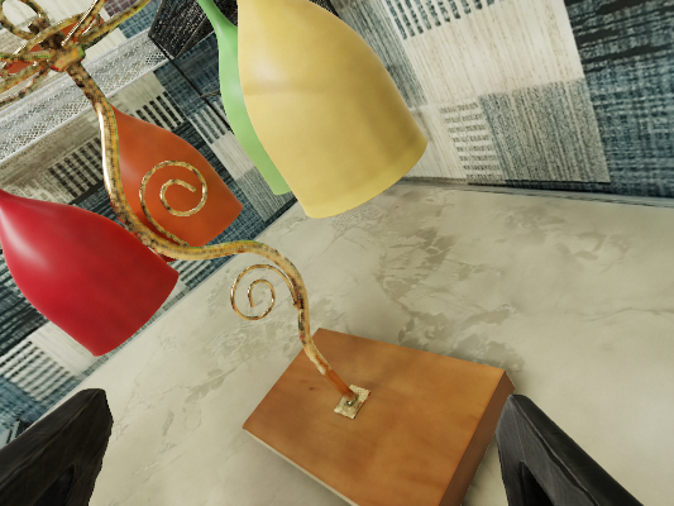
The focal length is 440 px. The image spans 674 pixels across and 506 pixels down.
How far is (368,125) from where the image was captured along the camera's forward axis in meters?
0.21

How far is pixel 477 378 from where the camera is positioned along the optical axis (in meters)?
0.30

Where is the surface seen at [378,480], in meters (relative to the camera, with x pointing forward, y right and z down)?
(0.283, 0.027, 0.146)

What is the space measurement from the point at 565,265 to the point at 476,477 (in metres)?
0.19

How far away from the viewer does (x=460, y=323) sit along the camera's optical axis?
0.38 m

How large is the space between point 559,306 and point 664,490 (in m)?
0.14

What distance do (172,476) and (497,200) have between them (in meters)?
0.45

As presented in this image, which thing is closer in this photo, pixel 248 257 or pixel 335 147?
pixel 335 147

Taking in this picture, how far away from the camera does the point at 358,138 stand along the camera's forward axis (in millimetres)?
213

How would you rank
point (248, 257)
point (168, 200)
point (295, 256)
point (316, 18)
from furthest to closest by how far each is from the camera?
point (248, 257) → point (295, 256) → point (168, 200) → point (316, 18)

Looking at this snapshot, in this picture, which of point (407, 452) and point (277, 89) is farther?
point (407, 452)

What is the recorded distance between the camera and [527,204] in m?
0.46

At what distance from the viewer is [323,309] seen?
0.53 metres

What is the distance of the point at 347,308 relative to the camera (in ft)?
1.64

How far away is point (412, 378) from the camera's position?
1.090 feet

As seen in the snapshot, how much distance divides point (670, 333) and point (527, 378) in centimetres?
9.2

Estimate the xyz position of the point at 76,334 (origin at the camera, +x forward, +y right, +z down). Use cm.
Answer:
(30.3, -17.5, 5.5)

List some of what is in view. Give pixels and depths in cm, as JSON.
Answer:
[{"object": "black mesh shelf organizer", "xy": [163, 37], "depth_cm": 66.6}, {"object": "red wine glass", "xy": [47, 258], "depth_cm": 28.1}, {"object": "wine glass rack", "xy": [435, 429], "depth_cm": 28.8}, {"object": "white wire basket", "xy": [17, 104], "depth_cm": 64.7}, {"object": "yellow wine glass", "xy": [342, 134], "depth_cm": 21.1}]
